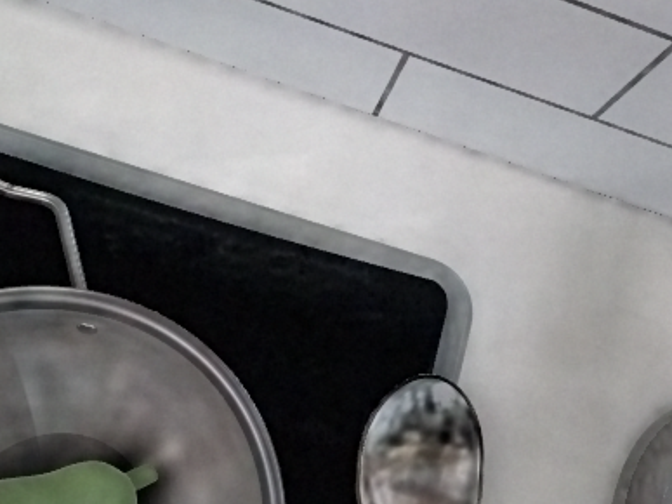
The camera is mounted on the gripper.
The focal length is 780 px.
1. How far from the camera would you say the spoon at (401, 456) is? Give it in centimetres.
18.8 cm
2. The point at (16, 79) — depth? Give it in centimetres.
20.4 cm
3. Which has the lower depth value, the point at (417, 26) or the point at (99, 98)?
the point at (417, 26)
4. How far does the point at (509, 106) lie from the point of view of this shot? Give it in centimetres.
19.5 cm
5. How much distance separates the camera from the point at (509, 338)? Give it in centimetres.
20.7 cm
6. Find the depth of the point at (158, 487). Give it in centimetres.
17.7 cm
